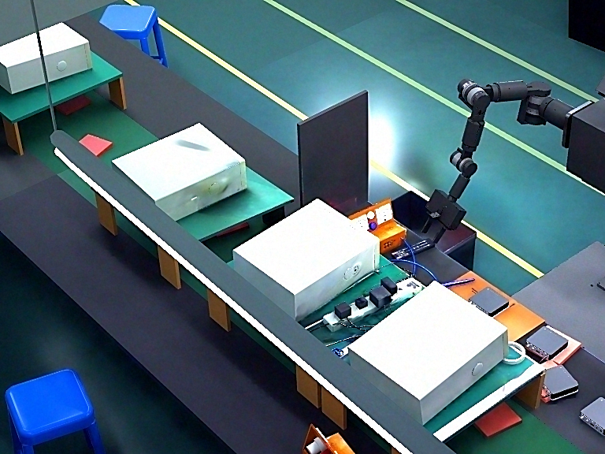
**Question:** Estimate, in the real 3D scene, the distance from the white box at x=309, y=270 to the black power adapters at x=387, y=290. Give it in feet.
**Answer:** 0.9

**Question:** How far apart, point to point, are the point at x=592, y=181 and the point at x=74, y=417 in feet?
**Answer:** 6.8

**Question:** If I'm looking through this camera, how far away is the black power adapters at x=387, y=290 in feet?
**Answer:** 14.3

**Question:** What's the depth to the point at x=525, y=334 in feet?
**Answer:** 14.7

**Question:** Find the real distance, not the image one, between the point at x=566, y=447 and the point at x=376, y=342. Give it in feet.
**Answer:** 2.3

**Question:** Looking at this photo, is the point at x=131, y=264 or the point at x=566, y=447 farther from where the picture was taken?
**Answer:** point at x=131, y=264

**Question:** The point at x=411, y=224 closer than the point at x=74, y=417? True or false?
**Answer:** false

